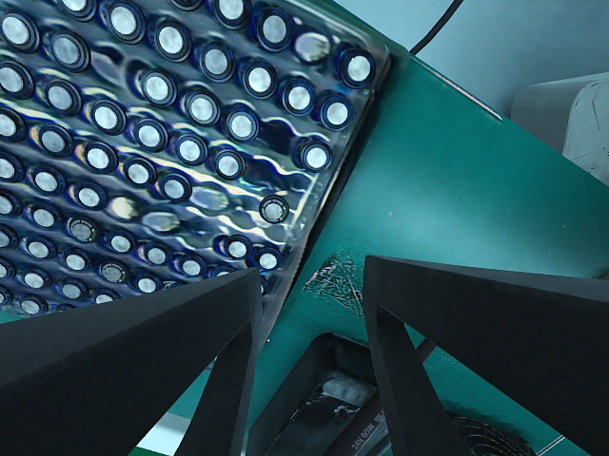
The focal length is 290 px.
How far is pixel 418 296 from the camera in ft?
0.14

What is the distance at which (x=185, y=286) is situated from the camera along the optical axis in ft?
0.14

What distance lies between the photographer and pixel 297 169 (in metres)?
0.14

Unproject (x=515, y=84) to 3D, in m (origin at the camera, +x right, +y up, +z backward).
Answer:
(0.591, 0.404, -0.813)

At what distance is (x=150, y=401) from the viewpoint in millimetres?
25

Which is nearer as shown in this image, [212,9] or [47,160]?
[212,9]

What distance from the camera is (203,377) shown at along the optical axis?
0.22 meters

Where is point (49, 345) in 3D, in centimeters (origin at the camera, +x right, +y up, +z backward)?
(-1.6, -0.8, -1.9)

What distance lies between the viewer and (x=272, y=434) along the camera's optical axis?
0.20 m

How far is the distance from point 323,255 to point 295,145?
7.1cm

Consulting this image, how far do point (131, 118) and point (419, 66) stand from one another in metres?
0.14

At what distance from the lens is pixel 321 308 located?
0.20m

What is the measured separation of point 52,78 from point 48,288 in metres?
0.12

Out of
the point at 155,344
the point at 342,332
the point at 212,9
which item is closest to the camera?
the point at 155,344

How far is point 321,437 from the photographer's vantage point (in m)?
0.20

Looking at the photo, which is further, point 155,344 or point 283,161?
point 283,161
